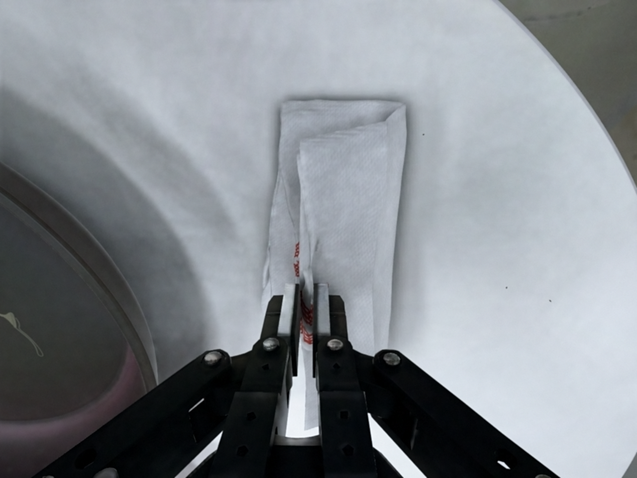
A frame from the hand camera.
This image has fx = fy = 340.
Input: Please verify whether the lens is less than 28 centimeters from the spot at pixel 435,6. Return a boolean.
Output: true
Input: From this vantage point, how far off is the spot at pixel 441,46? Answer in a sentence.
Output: In camera coordinates, the spot at pixel 441,46 has a depth of 16.5 centimeters.
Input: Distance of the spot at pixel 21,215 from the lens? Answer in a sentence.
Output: The spot at pixel 21,215 lies at roughly 14.0 centimeters from the camera.
